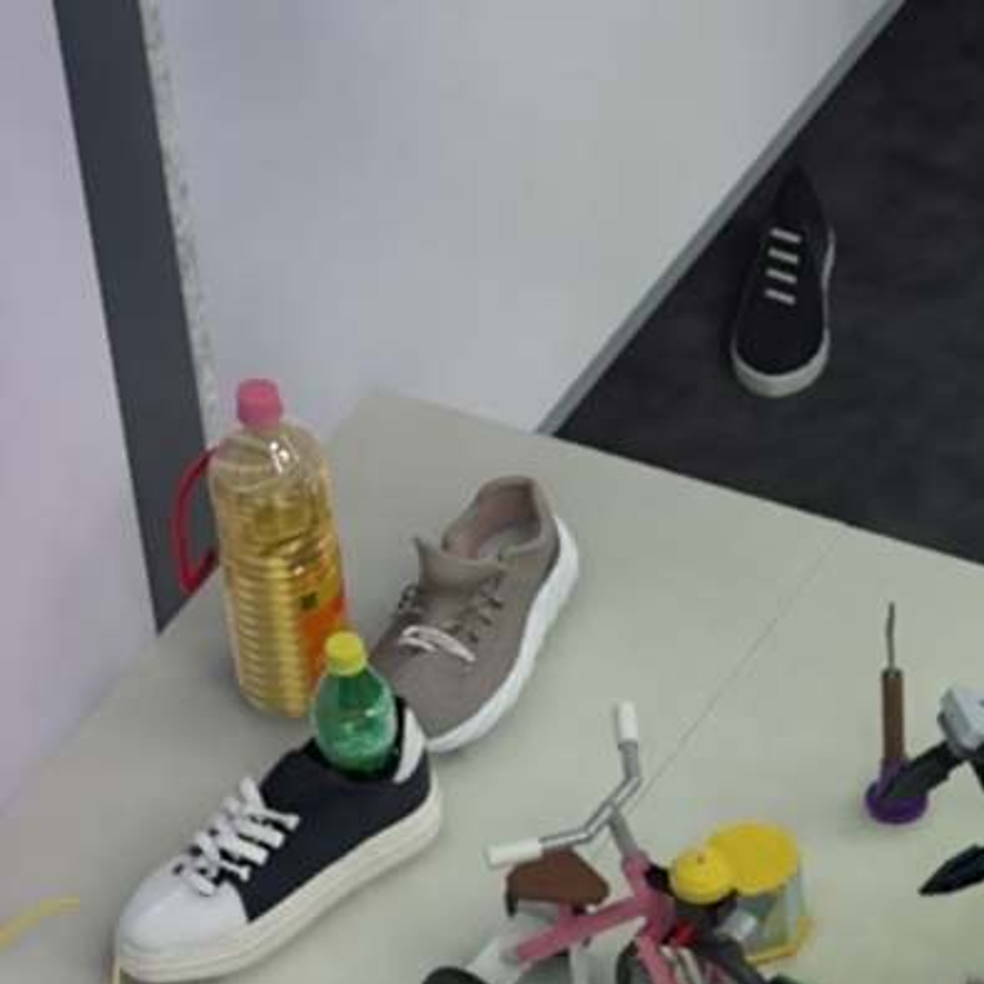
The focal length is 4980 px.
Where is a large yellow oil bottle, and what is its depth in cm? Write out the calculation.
Location: (295, 619)
Endpoints: (179, 578), (341, 557)
Apparent size = √((341 - 179)² + (578 - 557)²) = 163 px
Actual size ≈ 11.9 cm
Depth = focal length · actual size / apparent size = 4980 · 11.9 / 163 = 363.6 cm
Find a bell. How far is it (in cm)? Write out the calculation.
Location: (688, 880)
Endpoints: (700, 847), (710, 939)
Apparent size = √((710 - 700)² + (939 - 847)²) = 93 px
Actual size ≈ 6.4 cm
Depth = focal length · actual size / apparent size = 4980 · 6.4 / 93 = 342.7 cm
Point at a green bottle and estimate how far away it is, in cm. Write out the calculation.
Location: (342, 723)
Endpoints: (313, 731), (395, 721)
Apparent size = √((395 - 313)² + (731 - 721)²) = 83 px
Actual size ≈ 5.7 cm
Depth = focal length · actual size / apparent size = 4980 · 5.7 / 83 = 342.0 cm
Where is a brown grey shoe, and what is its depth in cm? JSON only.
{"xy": [506, 531], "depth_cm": 376.5}
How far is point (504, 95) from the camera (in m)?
4.054
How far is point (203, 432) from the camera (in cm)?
374.3
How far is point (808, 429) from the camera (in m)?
5.213
